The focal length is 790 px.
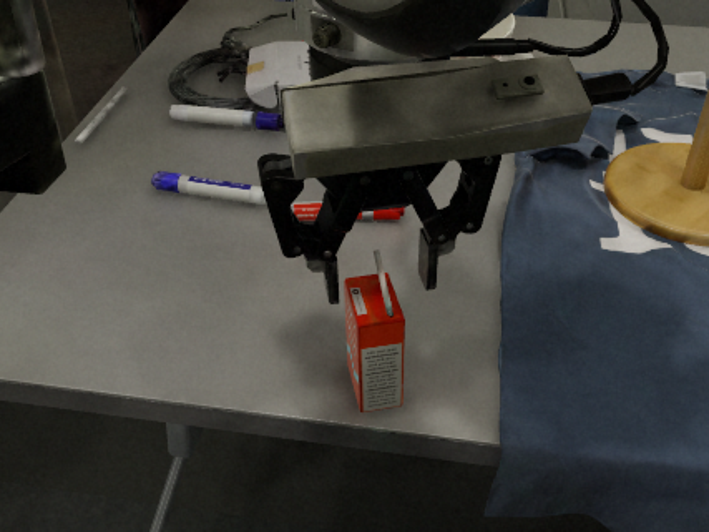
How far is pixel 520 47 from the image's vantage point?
43.0 cm

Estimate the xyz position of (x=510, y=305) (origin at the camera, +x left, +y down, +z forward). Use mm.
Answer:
(-127, 32, 644)

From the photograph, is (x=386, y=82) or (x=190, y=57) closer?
(x=386, y=82)

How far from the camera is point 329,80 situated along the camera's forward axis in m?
0.356

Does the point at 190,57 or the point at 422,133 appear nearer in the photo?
the point at 422,133

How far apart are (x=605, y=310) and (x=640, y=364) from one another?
0.062 metres

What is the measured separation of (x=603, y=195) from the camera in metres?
0.767

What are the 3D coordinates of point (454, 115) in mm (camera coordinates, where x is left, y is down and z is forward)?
(-43, -66, 345)

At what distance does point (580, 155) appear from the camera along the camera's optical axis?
0.799 metres

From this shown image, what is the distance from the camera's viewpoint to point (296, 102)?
345mm

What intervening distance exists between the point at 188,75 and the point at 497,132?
27.58 inches

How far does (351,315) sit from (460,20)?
12.39 inches

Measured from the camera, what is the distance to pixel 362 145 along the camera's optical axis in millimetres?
335

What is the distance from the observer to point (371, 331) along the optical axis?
0.514 metres

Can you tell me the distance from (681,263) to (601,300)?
8.6 centimetres

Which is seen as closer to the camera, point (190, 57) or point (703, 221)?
point (703, 221)

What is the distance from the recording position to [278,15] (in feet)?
3.599
